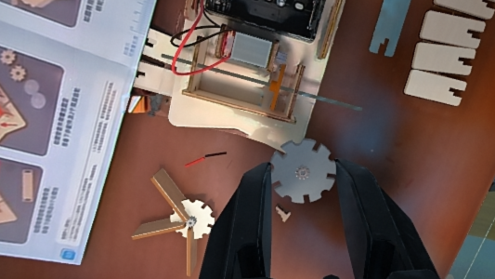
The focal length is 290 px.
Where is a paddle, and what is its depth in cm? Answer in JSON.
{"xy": [444, 61], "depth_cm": 17.0}
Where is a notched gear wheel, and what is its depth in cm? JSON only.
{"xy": [305, 167], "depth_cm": 11.9}
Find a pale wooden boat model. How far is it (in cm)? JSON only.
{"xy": [257, 24], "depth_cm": 15.6}
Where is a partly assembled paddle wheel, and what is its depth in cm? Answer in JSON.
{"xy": [194, 224], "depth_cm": 18.3}
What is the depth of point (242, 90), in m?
0.17
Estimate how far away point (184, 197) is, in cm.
19.0
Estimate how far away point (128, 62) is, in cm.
16.3
